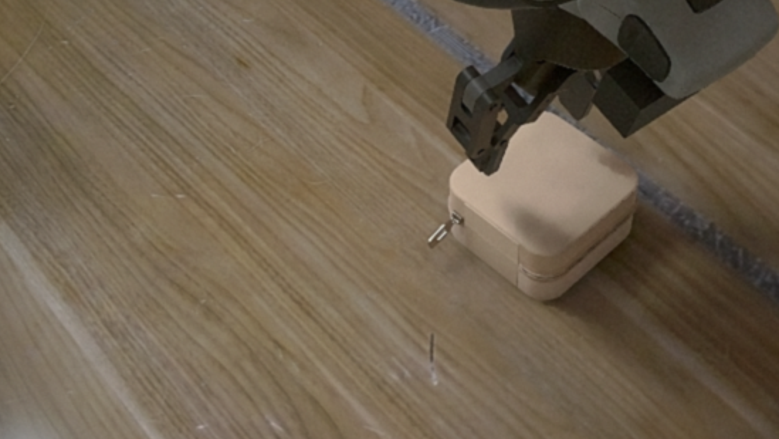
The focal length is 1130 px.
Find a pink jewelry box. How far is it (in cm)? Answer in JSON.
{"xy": [565, 182], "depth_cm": 72.7}
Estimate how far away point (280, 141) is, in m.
0.82
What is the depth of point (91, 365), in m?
0.72
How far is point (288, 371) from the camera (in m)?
0.71
